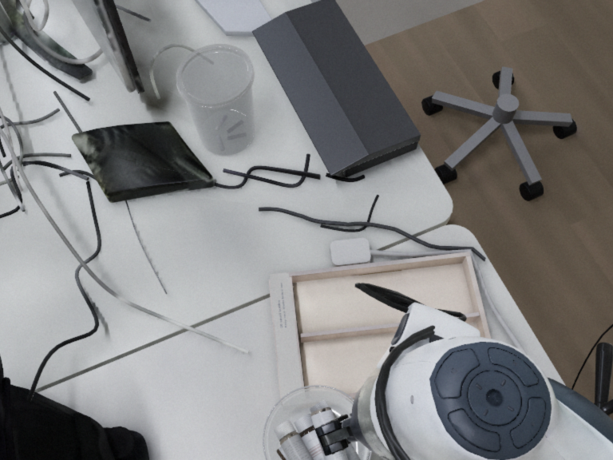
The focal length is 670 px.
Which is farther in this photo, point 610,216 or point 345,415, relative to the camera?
point 610,216

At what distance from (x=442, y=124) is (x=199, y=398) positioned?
1.281 metres

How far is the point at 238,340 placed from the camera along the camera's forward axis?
91.4cm

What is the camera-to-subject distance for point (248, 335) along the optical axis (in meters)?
0.917

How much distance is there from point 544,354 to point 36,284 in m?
0.709

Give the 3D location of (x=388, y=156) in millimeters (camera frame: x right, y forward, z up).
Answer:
(123, 1020, 111)

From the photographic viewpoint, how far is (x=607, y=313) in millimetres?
1672

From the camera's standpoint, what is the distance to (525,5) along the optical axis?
2117mm

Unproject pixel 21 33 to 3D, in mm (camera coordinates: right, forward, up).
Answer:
(-486, 1139, 335)

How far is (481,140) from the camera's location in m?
1.786

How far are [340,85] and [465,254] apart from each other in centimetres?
32.1

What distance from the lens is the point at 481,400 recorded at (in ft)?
1.303

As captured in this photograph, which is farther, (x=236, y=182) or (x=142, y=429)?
(x=236, y=182)

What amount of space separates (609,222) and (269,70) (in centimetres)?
111.2

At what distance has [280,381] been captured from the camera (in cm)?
86.1

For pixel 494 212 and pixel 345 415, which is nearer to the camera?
pixel 345 415

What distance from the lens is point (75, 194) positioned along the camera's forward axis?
40.12 inches
